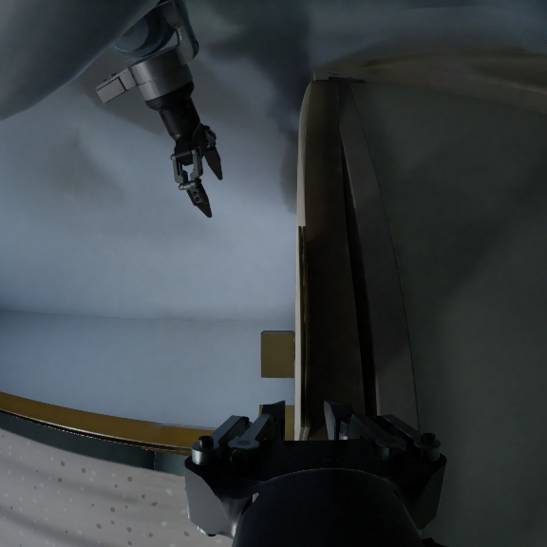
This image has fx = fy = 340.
Q: how far ahead along the gripper direction is the flat cardboard blank seen at (302, 298)
Use mm.
A: 34 millimetres from the fingertips.
Q: Relative to my fingertips, how far to the side is the spot at (518, 393) in mm?
A: Estimate: 208 millimetres to the right.
Q: Must the end effector translate rightward to align with the spot at (189, 129)?
A: no
Q: In the left-right direction, how far is the spot at (423, 243) from the fingers in mm?
A: For the spot at (423, 243): 135 millimetres to the right.
Q: To get the tool pointing straight at the flat cardboard blank seen at (302, 298), which way do I go and by how much in mm?
A: Roughly 1 millimetre to the left and 72 millimetres up.
